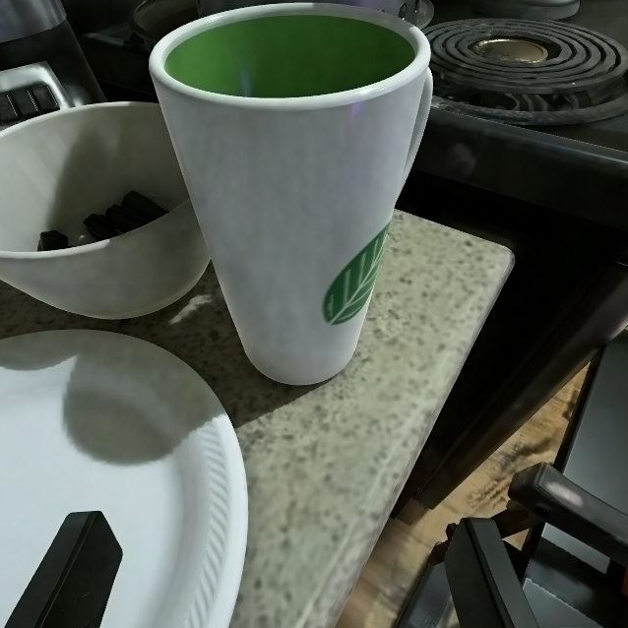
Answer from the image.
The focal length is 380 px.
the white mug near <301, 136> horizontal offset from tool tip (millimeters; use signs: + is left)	-5
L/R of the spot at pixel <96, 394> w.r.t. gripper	left
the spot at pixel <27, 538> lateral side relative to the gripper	left
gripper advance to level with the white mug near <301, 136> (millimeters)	50
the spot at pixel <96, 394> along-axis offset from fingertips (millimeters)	97
